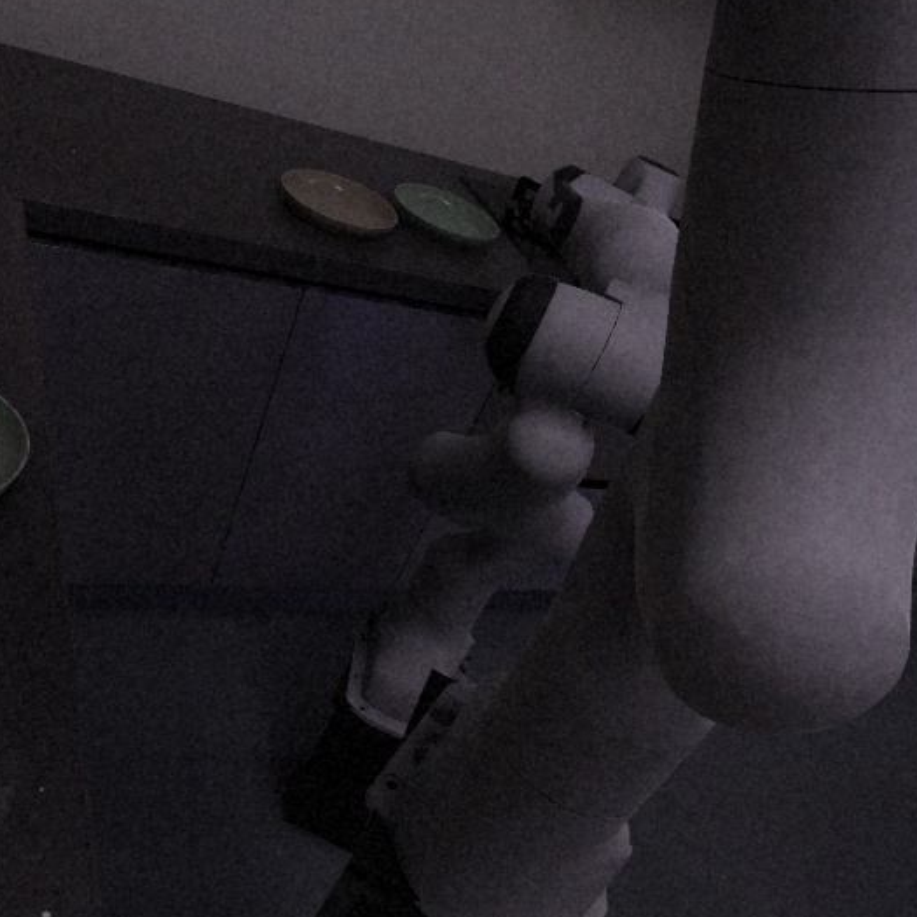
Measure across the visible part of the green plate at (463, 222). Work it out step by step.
True span ≈ 19.8 cm
Edges: (394, 191), (492, 240)
Span in the image = √((492 − 394)² + (240 − 191)²) = 110 px
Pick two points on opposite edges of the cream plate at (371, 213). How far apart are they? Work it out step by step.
True span ≈ 20.1 cm
Edges: (281, 181), (394, 226)
Span in the image = √((394 − 281)² + (226 − 181)²) = 122 px
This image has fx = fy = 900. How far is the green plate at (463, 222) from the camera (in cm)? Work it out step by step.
Distance = focal length × true span / span in the image = 900 × 19.8 / 110 = 162.0 cm
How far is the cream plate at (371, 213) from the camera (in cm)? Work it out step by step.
Distance = focal length × true span / span in the image = 900 × 20.1 / 122 = 148.3 cm
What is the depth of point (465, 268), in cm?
149.5
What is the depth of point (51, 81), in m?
1.485
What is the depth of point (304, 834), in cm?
157.6
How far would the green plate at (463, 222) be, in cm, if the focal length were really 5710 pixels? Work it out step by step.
Distance = focal length × true span / span in the image = 5710 × 19.8 / 110 = 1027.8 cm
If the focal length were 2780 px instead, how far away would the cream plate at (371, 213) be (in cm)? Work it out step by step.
Distance = focal length × true span / span in the image = 2780 × 20.1 / 122 = 458.0 cm
